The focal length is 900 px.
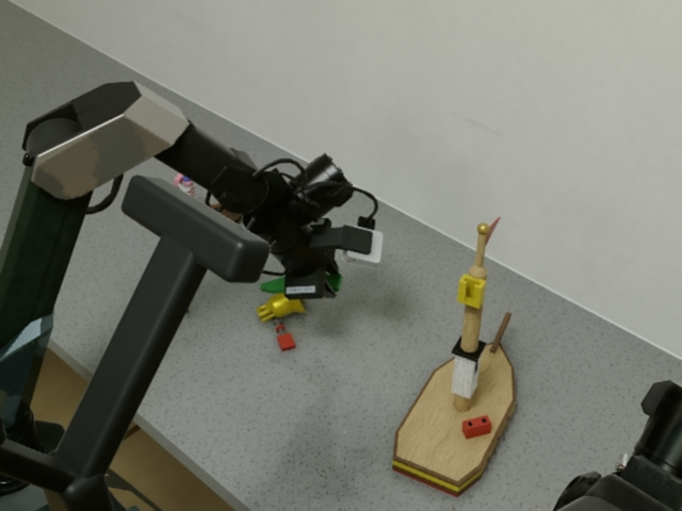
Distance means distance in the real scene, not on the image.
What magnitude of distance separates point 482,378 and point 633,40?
17.77 inches

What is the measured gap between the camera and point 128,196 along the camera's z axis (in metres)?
0.661

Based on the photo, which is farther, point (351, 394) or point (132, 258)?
point (132, 258)

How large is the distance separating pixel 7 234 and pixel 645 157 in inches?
29.34

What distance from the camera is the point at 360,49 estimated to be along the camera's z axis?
1366mm

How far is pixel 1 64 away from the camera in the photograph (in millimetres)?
1887

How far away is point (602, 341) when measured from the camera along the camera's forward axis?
4.079 feet

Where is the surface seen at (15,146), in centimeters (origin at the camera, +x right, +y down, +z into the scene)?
(-59.4, -19.9, 163.9)

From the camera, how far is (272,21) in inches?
58.27

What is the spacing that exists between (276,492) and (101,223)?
60.9 centimetres

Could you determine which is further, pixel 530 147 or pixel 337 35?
pixel 337 35

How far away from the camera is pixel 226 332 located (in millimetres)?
1261

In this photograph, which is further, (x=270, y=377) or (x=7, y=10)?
(x=7, y=10)

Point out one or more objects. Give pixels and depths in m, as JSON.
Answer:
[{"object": "ship", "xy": [470, 433], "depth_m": 1.077}]

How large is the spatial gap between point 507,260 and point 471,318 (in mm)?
368

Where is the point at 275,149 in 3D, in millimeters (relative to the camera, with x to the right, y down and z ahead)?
(-119, -192, 1626)

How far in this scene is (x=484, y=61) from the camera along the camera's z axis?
1210 mm

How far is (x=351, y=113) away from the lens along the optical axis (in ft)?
4.762
